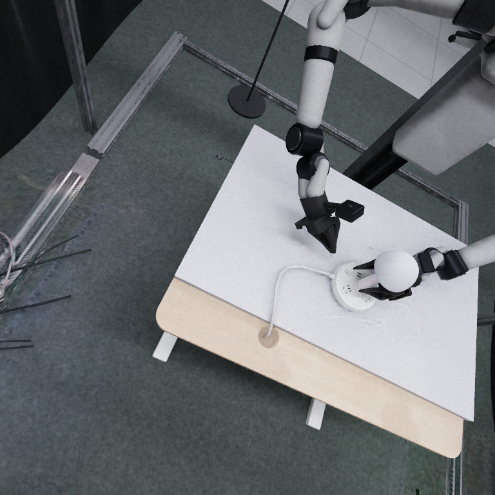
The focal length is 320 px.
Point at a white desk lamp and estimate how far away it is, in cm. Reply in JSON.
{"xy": [399, 275], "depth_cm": 61.7}
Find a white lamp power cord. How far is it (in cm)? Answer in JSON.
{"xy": [274, 310], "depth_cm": 69.3}
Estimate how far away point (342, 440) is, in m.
1.29
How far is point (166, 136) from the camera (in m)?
1.54
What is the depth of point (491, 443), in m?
1.50
